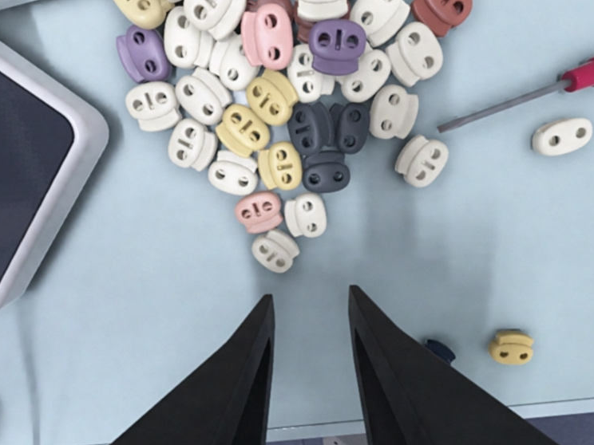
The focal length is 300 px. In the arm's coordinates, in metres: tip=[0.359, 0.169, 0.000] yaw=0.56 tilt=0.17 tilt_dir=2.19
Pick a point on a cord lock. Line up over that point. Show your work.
Cord lock: at (259, 218)
Spot straight below the gripper: (310, 266)
Error right in the image ≈ -0.020 m
Error up in the image ≈ 0.026 m
Image right, in the arm's axes = (cos(yaw), sin(yaw)) = (cos(0.56), sin(0.56)) = (0.847, 0.531)
Image up, in the arm's axes = (-sin(yaw), cos(yaw)) = (-0.531, 0.847)
Move = error right × image right + error up × image up = -0.020 × (0.847, 0.531) + 0.026 × (-0.531, 0.847) = (-0.031, 0.011) m
New position = tip + move = (0.359, 0.169) + (-0.031, 0.011) = (0.328, 0.180) m
Distance to move = √((-0.031)² + 0.011²) = 0.033 m
Already lined up (within 0.02 m)? 0.033 ≥ 0.02, so no
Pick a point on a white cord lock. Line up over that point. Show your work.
White cord lock: at (194, 144)
Spot straight below the gripper: (310, 266)
Error right in the image ≈ -0.043 m
Error up in the image ≈ 0.058 m
Image right, in the arm's axes = (cos(yaw), sin(yaw)) = (cos(0.56), sin(0.56)) = (0.847, 0.531)
Image up, in the arm's axes = (-sin(yaw), cos(yaw)) = (-0.531, 0.847)
Move = error right × image right + error up × image up = -0.043 × (0.847, 0.531) + 0.058 × (-0.531, 0.847) = (-0.067, 0.026) m
New position = tip + move = (0.359, 0.169) + (-0.067, 0.026) = (0.292, 0.195) m
Distance to move = √((-0.067)² + 0.026²) = 0.072 m
Already lined up (within 0.02 m)? 0.072 ≥ 0.02, so no
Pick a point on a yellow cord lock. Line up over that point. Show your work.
Yellow cord lock: at (284, 101)
Spot straight below the gripper: (310, 266)
Error right in the image ≈ -0.007 m
Error up in the image ≈ 0.072 m
Image right, in the arm's axes = (cos(yaw), sin(yaw)) = (cos(0.56), sin(0.56)) = (0.847, 0.531)
Image up, in the arm's axes = (-sin(yaw), cos(yaw)) = (-0.531, 0.847)
Move = error right × image right + error up × image up = -0.007 × (0.847, 0.531) + 0.072 × (-0.531, 0.847) = (-0.044, 0.057) m
New position = tip + move = (0.359, 0.169) + (-0.044, 0.057) = (0.315, 0.226) m
Distance to move = √((-0.044)² + 0.057²) = 0.072 m
Already lined up (within 0.02 m)? 0.072 ≥ 0.02, so no
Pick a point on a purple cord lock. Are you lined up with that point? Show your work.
Purple cord lock: at (152, 49)
Spot straight below the gripper: (310, 266)
Error right in the image ≈ -0.053 m
Error up in the image ≈ 0.091 m
Image right, in the arm's axes = (cos(yaw), sin(yaw)) = (cos(0.56), sin(0.56)) = (0.847, 0.531)
Image up, in the arm's axes = (-sin(yaw), cos(yaw)) = (-0.531, 0.847)
Move = error right × image right + error up × image up = -0.053 × (0.847, 0.531) + 0.091 × (-0.531, 0.847) = (-0.093, 0.049) m
New position = tip + move = (0.359, 0.169) + (-0.093, 0.049) = (0.266, 0.218) m
Distance to move = √((-0.093)² + 0.049²) = 0.105 m
Lined up (within 0.02 m)? 0.105 ≥ 0.02, so no
